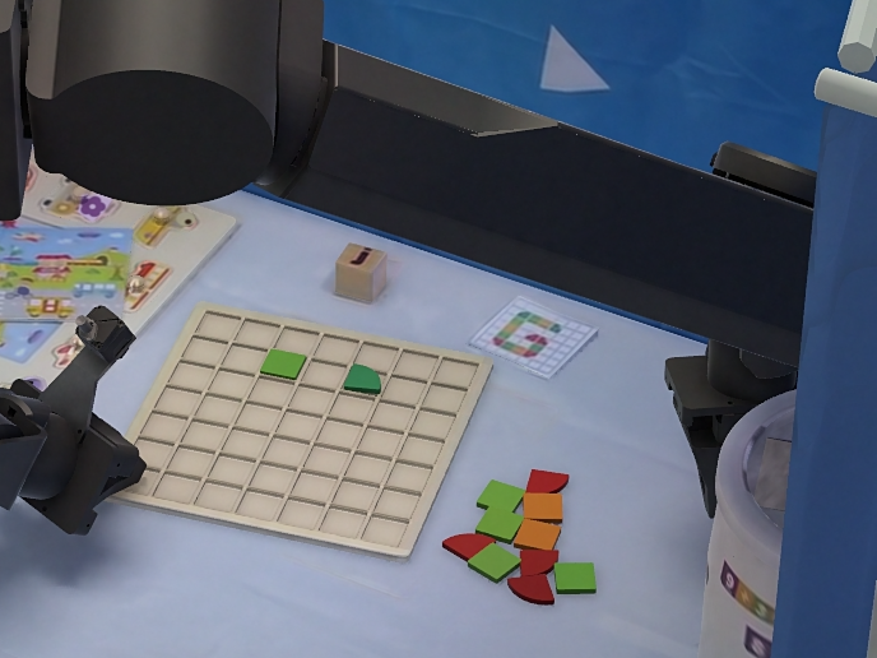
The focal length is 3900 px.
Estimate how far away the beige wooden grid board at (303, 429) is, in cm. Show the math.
Physical size: about 22.0 cm
Edges: (145, 397), (452, 461)
Size in the image = sqrt((452 - 145)^2 + (461 - 397)^2) = 314 px
Depth = focal length * physical size / size in the image = 3900 * 22.0 / 314 = 273.2 cm
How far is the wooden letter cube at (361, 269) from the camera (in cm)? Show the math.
Physical size: about 3.6 cm
Edges: (354, 296), (367, 247)
Size in the image = sqrt((367 - 354)^2 + (296 - 247)^2) = 51 px
Depth = focal length * physical size / size in the image = 3900 * 3.6 / 51 = 275.3 cm
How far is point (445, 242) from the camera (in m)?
2.054
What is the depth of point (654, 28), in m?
2.633
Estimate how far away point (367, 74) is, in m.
2.016
